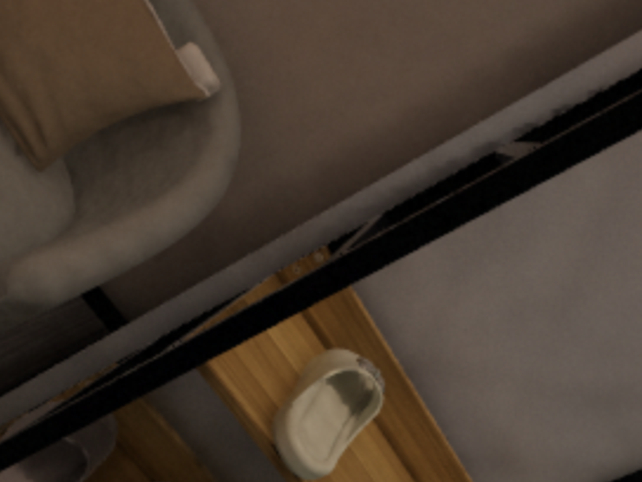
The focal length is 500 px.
How far does the cream slipper at (x=315, y=428) lie from the point of view of this shot?
21.2 in.
between the spot at pixel (x=173, y=119) and the spot at pixel (x=138, y=383) which is further from camera
The spot at pixel (x=173, y=119).
Measured from the camera, is the spot at pixel (x=130, y=50) farther than the spot at pixel (x=466, y=171)? Return a boolean.
True
Is the spot at pixel (x=319, y=421) located more distant from the camera compared to the spot at pixel (x=50, y=204)? Return a boolean.
False
